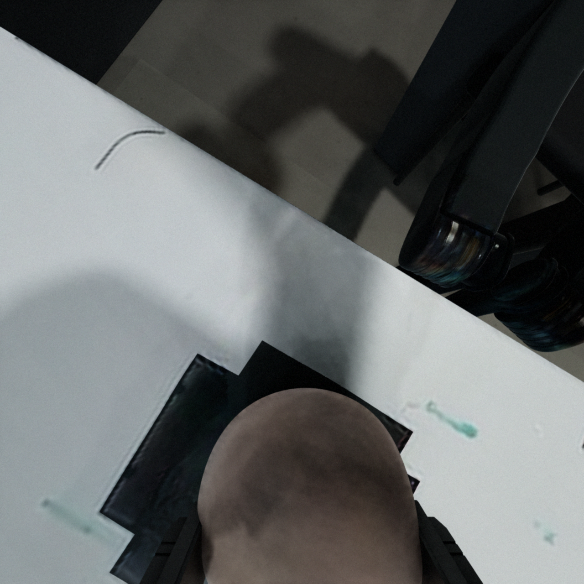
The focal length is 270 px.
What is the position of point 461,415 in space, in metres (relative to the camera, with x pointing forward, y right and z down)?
(0.160, 0.101, 0.074)

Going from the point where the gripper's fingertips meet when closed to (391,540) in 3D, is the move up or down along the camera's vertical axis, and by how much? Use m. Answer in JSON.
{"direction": "up", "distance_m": 0.017}

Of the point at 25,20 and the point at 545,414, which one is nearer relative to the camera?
the point at 545,414

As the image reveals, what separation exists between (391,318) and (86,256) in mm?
187

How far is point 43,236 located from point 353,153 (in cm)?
96.9

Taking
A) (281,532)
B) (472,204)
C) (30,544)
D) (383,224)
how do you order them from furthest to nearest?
(383,224) > (472,204) > (30,544) > (281,532)

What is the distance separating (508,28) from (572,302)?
1.539 ft

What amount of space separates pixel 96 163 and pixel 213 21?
3.918 feet

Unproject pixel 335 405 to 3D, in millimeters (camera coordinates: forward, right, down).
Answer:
(108, 17, 46)

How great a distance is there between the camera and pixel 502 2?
1.437 ft

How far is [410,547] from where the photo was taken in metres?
0.085

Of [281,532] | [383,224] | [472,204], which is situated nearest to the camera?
[281,532]

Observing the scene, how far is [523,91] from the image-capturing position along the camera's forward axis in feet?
1.180

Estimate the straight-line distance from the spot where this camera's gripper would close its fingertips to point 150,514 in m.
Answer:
0.101

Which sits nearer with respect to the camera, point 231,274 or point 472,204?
point 231,274

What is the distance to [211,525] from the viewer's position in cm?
9.1

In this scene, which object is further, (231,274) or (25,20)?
(25,20)

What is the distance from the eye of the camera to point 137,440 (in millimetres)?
155

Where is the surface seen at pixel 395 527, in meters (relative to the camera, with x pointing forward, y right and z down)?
(0.085, 0.033, 0.074)

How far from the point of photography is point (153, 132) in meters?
0.165

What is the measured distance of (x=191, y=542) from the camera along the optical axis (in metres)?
0.089

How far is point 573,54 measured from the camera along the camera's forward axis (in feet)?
1.176

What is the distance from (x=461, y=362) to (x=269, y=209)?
0.149 m

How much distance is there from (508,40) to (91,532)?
817 mm

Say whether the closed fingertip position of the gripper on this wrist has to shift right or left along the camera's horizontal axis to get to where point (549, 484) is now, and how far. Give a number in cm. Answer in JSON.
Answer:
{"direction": "right", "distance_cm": 14.6}

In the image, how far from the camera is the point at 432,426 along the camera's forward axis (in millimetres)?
159

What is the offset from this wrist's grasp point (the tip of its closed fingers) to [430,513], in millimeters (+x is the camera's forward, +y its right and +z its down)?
(45, 75, 35)
